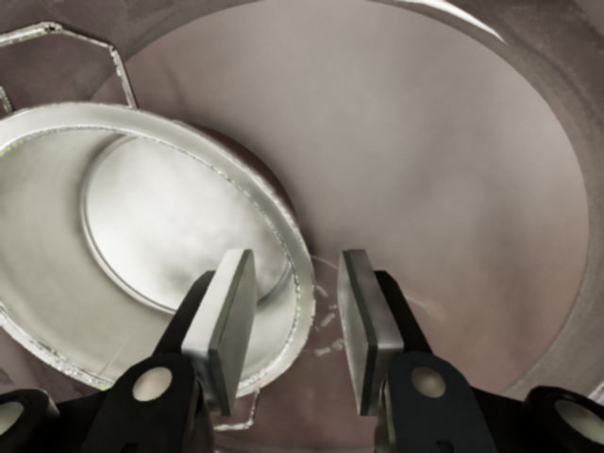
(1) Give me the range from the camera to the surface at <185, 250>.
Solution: ~110 millimeters
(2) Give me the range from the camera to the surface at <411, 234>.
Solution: ~104 millimeters
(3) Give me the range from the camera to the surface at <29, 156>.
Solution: ~69 millimeters
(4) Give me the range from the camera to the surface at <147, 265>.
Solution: ~115 millimeters
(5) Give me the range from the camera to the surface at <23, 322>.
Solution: ~86 millimeters
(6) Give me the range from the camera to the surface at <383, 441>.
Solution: ~45 millimeters
